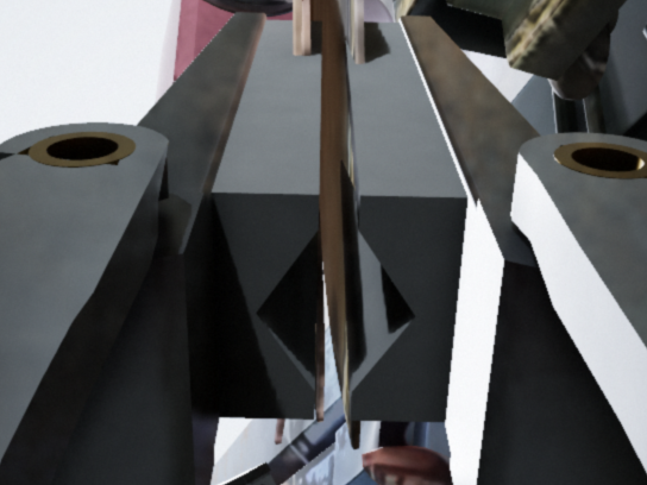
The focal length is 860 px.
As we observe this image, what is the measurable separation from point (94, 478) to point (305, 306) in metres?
0.027

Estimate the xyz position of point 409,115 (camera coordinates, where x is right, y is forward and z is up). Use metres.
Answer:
(0.008, 0.077, 0.011)

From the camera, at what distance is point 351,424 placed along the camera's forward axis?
0.353ft

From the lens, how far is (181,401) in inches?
2.03

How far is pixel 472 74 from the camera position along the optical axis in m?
0.087

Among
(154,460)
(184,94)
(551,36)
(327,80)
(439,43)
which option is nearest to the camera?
(154,460)

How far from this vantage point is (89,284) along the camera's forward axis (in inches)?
1.37

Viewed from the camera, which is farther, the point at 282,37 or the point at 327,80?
the point at 327,80

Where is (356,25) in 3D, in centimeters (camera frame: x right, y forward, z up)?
(0.4, 9.2, 2.3)

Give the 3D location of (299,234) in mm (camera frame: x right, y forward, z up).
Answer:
(-2, 61, 1)

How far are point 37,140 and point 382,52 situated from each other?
0.056m

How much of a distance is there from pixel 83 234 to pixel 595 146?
0.030 m

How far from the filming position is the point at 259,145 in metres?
0.068

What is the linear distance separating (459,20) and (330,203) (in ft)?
0.816

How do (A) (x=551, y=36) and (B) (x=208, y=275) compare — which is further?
(A) (x=551, y=36)

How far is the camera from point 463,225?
0.198 ft

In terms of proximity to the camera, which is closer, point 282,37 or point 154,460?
point 154,460

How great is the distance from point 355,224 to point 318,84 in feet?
0.051

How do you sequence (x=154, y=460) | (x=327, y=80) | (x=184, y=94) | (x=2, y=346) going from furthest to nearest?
(x=327, y=80) → (x=184, y=94) → (x=154, y=460) → (x=2, y=346)

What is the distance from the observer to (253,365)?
0.215ft

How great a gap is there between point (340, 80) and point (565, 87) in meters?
0.294

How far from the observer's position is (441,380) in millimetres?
66

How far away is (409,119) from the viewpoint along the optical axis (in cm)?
7.6
